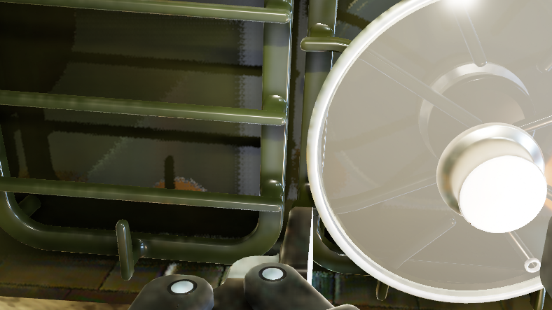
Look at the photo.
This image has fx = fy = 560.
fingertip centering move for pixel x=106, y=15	Left 170 mm / up 49 mm.
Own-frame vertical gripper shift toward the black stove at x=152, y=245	Down.
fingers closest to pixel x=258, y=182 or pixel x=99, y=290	Pixel x=258, y=182.
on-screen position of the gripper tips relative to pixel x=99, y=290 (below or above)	Above.
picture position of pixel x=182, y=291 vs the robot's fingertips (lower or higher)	Lower.
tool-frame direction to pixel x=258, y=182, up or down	Down.
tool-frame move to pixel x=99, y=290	Left 212 mm / down 160 mm / forward 222 mm.
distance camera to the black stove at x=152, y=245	381 mm.
